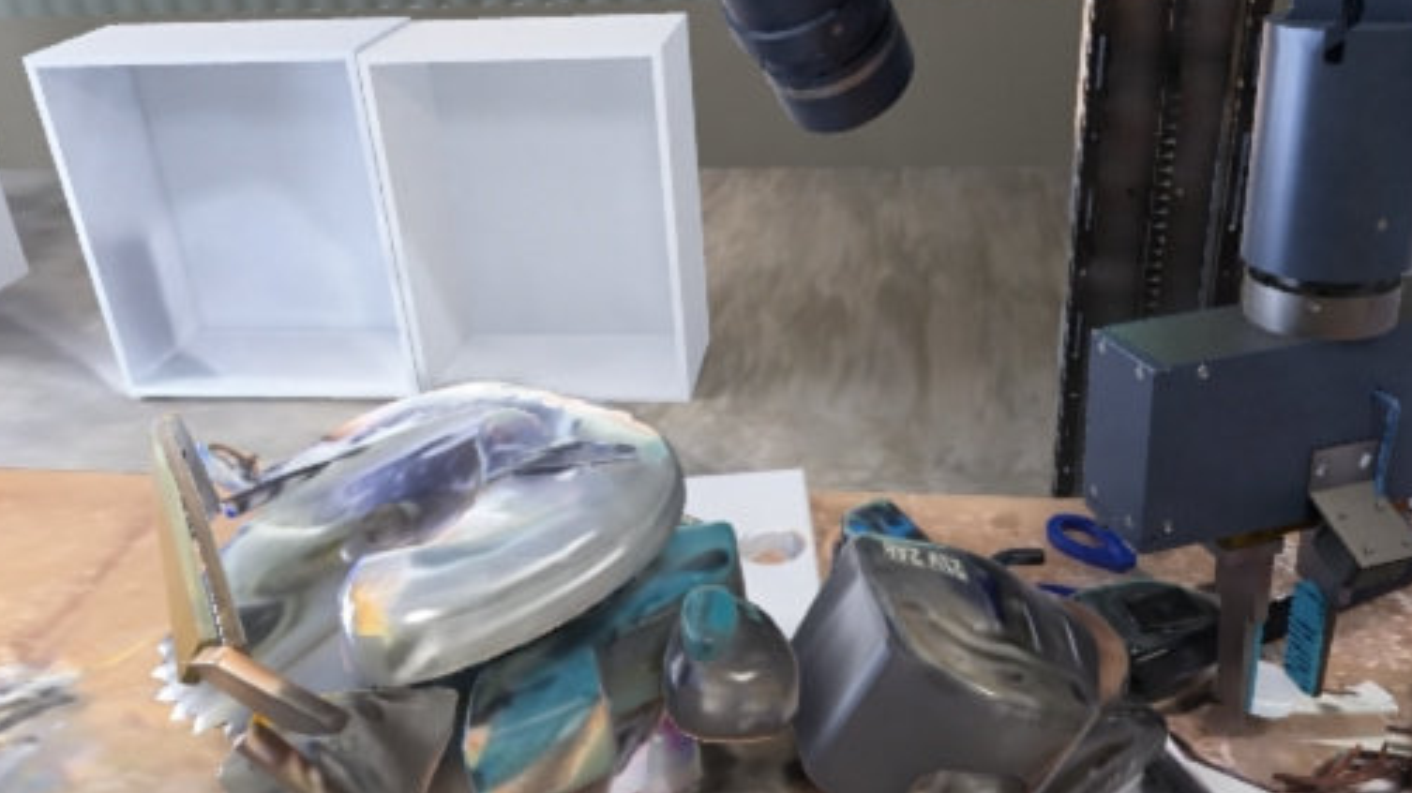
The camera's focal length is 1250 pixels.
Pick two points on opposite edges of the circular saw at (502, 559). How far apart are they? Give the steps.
Real span ≈ 19.1 cm
Edges: (194, 730), (680, 461)
Span in the image = √((680 - 194)² + (730 - 461)²) = 555 px
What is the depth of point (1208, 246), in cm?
109.7
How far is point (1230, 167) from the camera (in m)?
1.030
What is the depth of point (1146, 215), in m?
1.094
